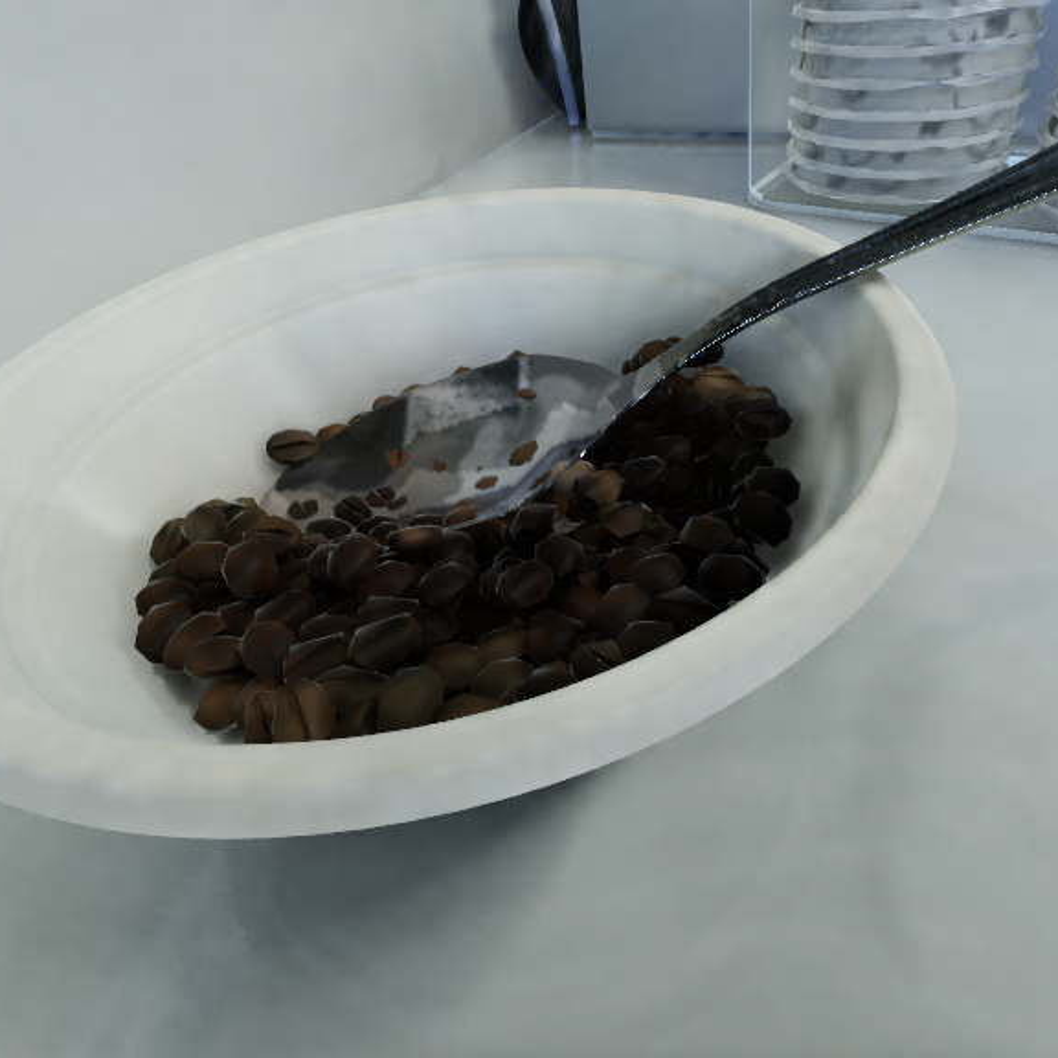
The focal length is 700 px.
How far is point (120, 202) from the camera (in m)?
0.221
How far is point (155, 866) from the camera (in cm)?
11.0
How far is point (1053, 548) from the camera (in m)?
0.141
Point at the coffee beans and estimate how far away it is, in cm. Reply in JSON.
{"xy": [212, 526], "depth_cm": 12.5}
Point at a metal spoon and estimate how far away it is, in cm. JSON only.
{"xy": [463, 432], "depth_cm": 15.4}
